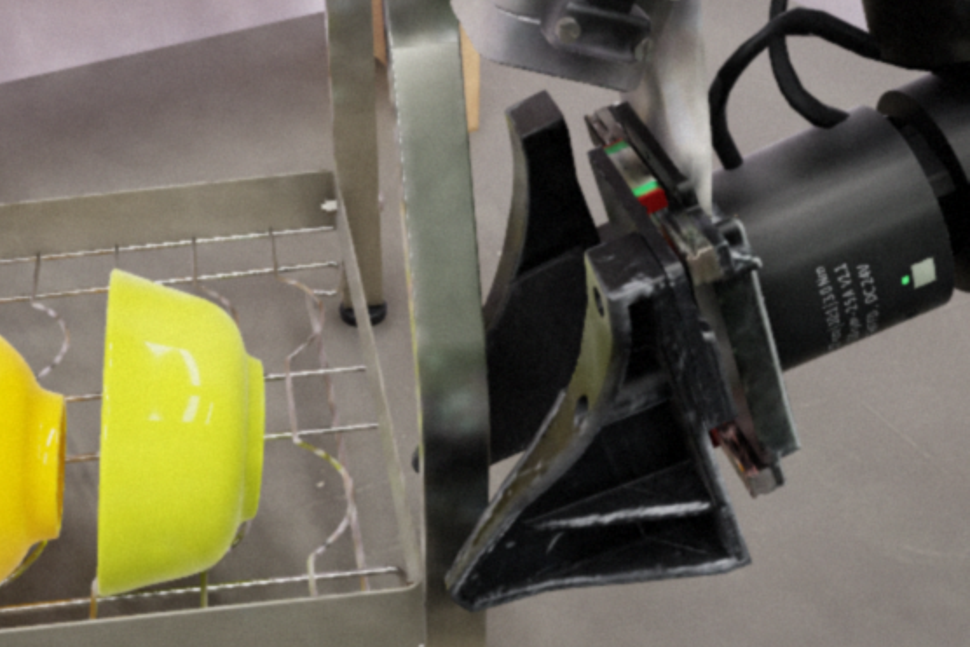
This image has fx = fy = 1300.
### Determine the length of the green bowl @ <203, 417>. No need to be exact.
~10 centimetres

